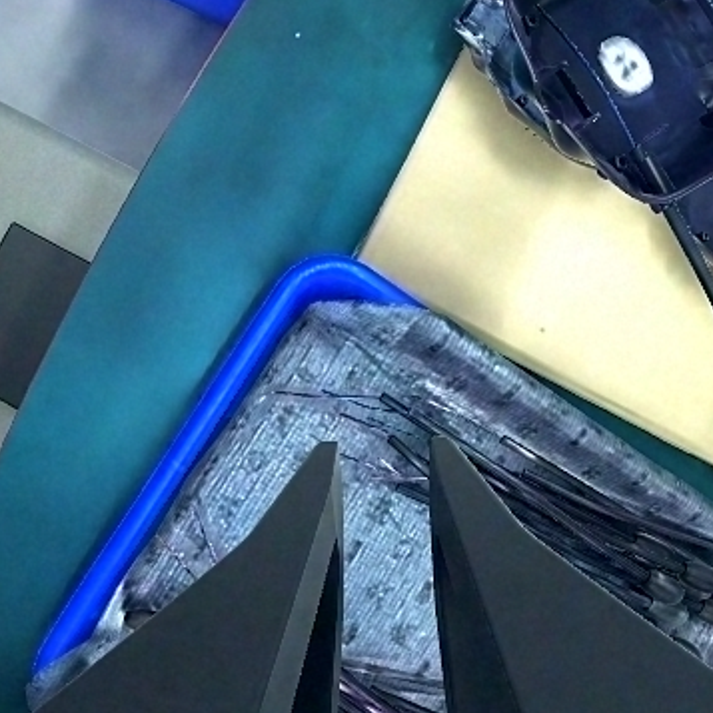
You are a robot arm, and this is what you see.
the spot at (432, 244) z-depth (millimetres) ... 366
the spot at (612, 398) depth from viewpoint (millimetres) ... 381
lens-to-spot at (632, 510) distance (millimetres) ... 372
depth at the spot at (362, 410) (millimetres) ... 355
depth to the spot at (414, 338) (millimetres) ... 341
depth at the spot at (640, 576) (millimetres) ... 359
